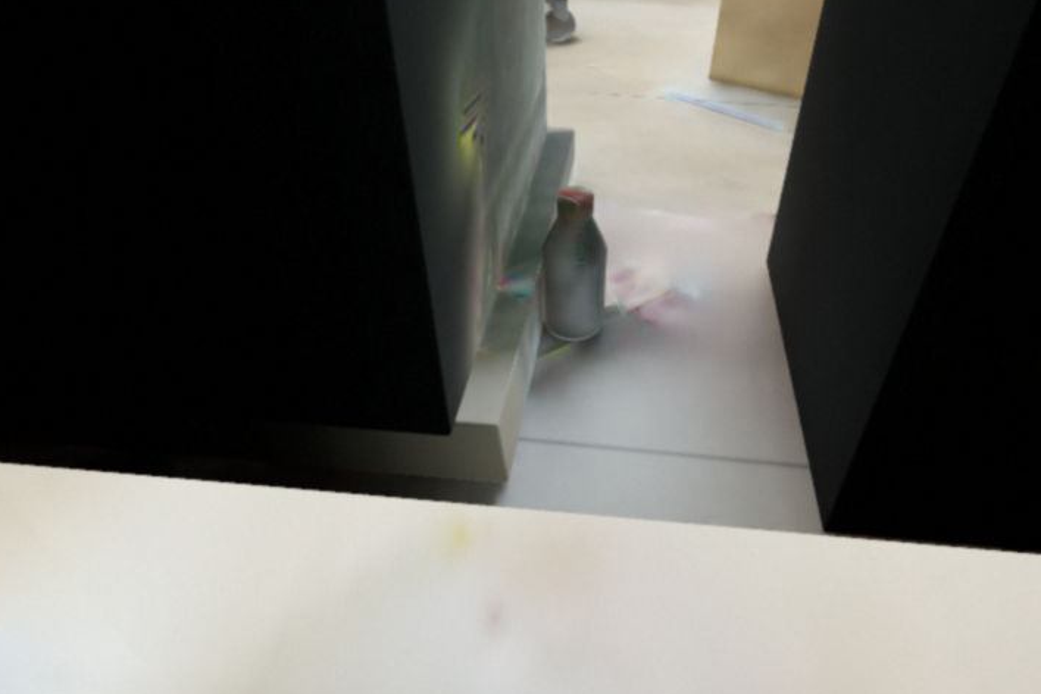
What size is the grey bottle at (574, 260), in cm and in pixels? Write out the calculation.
Actual span ≈ 12.9 cm
Edge pixels: (574, 186), (574, 341)
Span in pixels = 341 - 186 = 155 px
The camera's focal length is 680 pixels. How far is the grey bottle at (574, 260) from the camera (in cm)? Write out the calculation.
Depth = focal length * actual span / span in pixels = 680 * 12.9 / 155 = 56.6 cm
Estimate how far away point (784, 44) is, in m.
0.976
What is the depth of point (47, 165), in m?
0.314
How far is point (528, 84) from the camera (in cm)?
60.6
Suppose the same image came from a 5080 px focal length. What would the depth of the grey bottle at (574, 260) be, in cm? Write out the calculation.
Depth = focal length * actual span / span in pixels = 5080 * 12.9 / 155 = 422.8 cm
